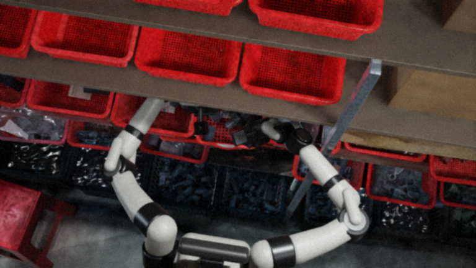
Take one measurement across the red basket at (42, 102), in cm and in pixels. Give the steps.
Actual size ~ 28.5 cm
Edges: (27, 95), (110, 109)
Size in pixels = sqrt((110 - 27)**2 + (109 - 95)**2) = 84 px
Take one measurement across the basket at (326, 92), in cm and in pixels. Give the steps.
Actual size ~ 28.4 cm
Edges: (240, 67), (343, 84)
Size in pixels = sqrt((343 - 240)**2 + (84 - 67)**2) = 104 px
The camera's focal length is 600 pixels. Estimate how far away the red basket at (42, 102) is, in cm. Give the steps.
Depth = focal length * actual size / size in pixels = 600 * 28.5 / 84 = 203.6 cm
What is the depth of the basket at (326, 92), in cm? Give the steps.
Depth = focal length * actual size / size in pixels = 600 * 28.4 / 104 = 163.8 cm
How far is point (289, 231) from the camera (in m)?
3.024
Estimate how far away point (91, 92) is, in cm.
212.0
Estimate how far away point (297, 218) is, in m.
3.048
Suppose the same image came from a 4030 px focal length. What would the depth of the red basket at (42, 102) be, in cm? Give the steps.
Depth = focal length * actual size / size in pixels = 4030 * 28.5 / 84 = 1367.3 cm
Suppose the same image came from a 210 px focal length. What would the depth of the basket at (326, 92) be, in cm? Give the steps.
Depth = focal length * actual size / size in pixels = 210 * 28.4 / 104 = 57.3 cm
